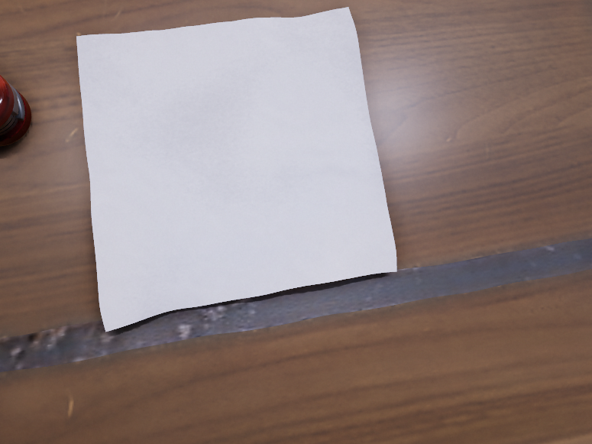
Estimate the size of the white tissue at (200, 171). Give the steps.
True span ~ 14.9 cm
Edges: (90, 183), (377, 153)
Span in pixels = sqrt((377 - 90)**2 + (183 - 153)**2) = 289 px
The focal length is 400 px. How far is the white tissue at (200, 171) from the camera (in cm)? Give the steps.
Depth = focal length * true span / span in pixels = 400 * 14.9 / 289 = 20.6 cm
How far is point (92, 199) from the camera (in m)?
0.20
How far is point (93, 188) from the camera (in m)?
0.20
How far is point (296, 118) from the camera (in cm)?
21.2
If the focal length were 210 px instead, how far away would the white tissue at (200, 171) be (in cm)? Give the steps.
Depth = focal length * true span / span in pixels = 210 * 14.9 / 289 = 10.8 cm
